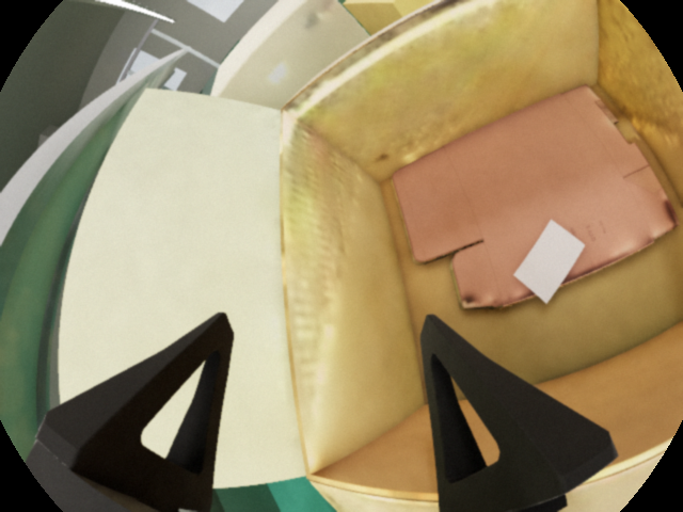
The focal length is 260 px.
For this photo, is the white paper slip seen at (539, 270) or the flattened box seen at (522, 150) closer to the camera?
white paper slip
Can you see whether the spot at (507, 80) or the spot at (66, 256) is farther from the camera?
spot at (66, 256)
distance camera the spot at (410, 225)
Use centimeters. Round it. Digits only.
36
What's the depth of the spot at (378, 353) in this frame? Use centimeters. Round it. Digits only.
25
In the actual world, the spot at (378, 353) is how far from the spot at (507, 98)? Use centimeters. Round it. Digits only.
37
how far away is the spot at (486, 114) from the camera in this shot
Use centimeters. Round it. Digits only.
29
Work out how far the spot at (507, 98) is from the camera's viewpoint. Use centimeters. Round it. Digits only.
26
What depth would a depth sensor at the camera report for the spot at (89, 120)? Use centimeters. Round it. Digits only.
26
